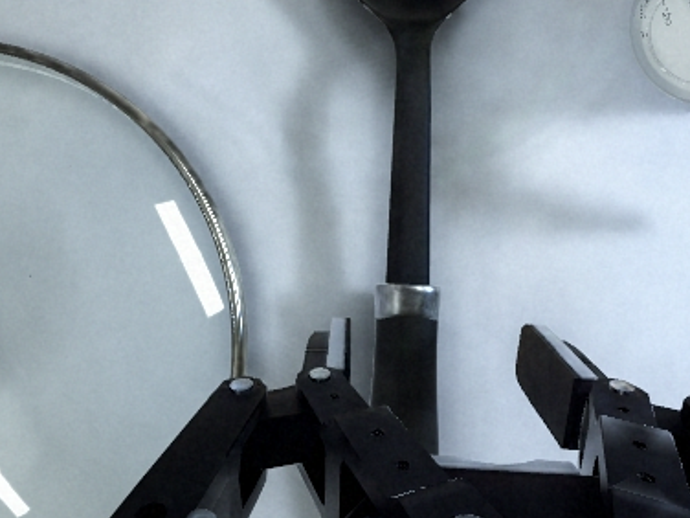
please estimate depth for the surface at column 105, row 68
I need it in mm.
198 millimetres

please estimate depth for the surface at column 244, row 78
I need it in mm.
200 millimetres

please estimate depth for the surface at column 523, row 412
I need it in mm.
198 millimetres

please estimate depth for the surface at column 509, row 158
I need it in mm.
202 millimetres

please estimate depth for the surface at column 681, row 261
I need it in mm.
203 millimetres

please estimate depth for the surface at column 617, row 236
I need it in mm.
203 millimetres

